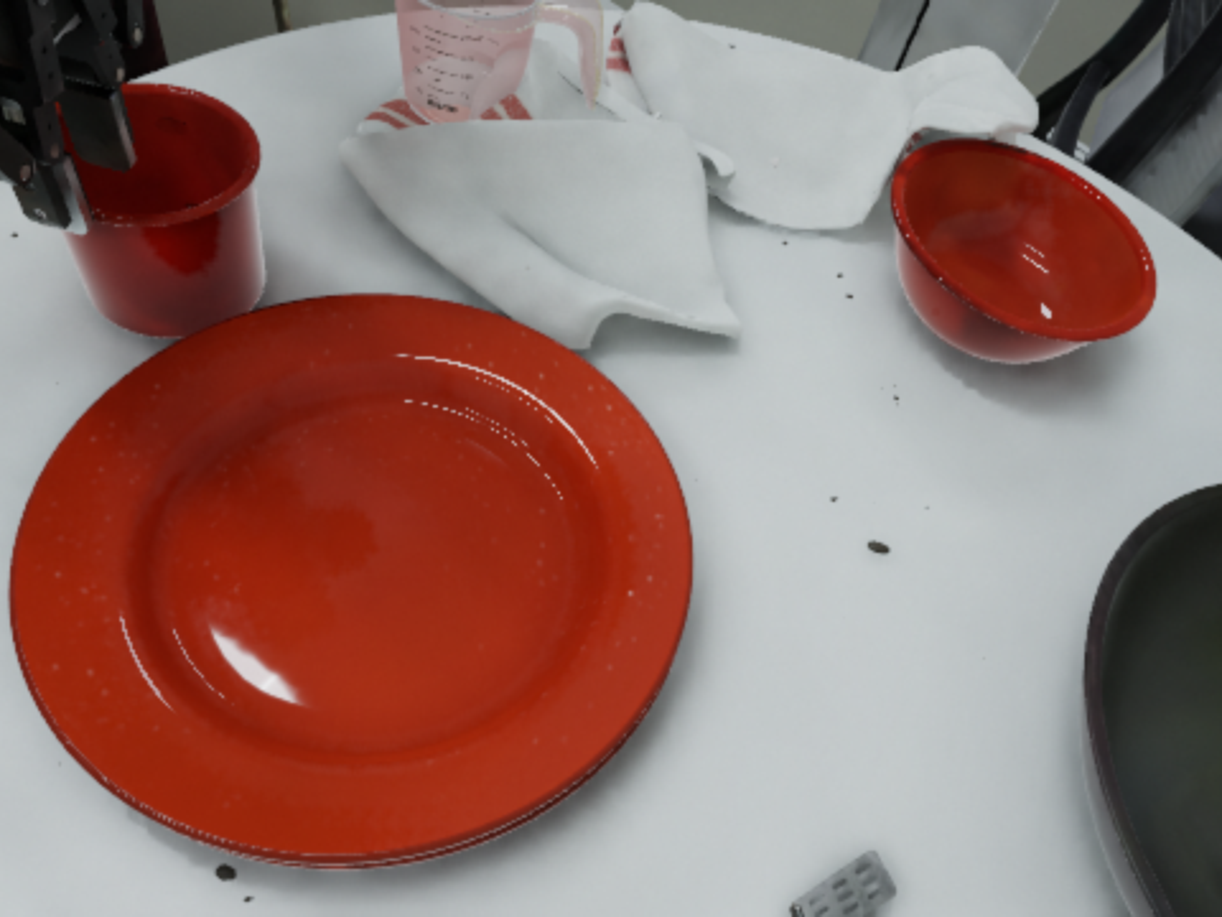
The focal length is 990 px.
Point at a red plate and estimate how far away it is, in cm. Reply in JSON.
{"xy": [355, 653], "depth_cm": 39.0}
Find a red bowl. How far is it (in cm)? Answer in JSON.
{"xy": [971, 276], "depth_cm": 62.8}
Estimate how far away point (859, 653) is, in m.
0.459
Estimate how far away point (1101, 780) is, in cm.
38.4
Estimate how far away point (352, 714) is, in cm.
37.9
